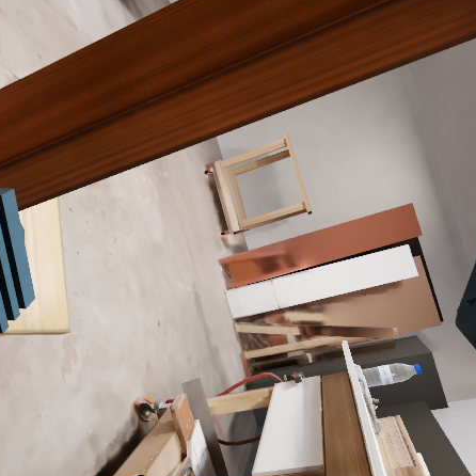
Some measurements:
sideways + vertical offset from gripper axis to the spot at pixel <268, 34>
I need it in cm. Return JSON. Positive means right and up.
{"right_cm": 0.9, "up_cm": 4.6}
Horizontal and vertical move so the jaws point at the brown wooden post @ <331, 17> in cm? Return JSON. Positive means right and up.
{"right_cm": 3.1, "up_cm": 5.1}
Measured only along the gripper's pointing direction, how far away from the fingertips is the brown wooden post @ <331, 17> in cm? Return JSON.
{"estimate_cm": 9.7}
